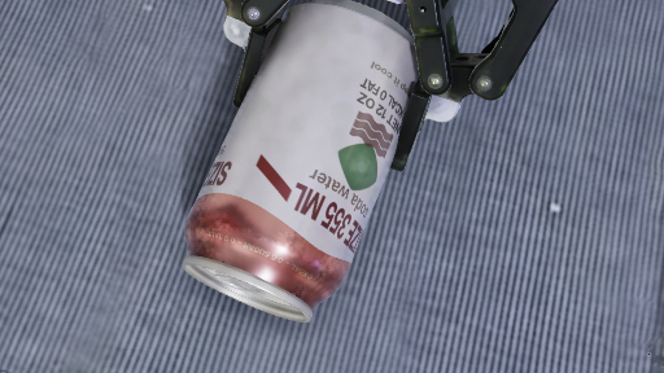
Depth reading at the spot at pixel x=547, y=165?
Around 18.5 inches
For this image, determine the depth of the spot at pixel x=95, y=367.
Around 16.7 inches
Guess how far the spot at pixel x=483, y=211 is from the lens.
Around 18.1 inches
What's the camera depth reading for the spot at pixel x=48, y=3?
Around 19.4 inches
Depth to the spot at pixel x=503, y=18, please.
Around 19.7 inches
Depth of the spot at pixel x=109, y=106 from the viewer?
Around 18.6 inches
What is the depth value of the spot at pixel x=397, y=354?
Around 17.0 inches
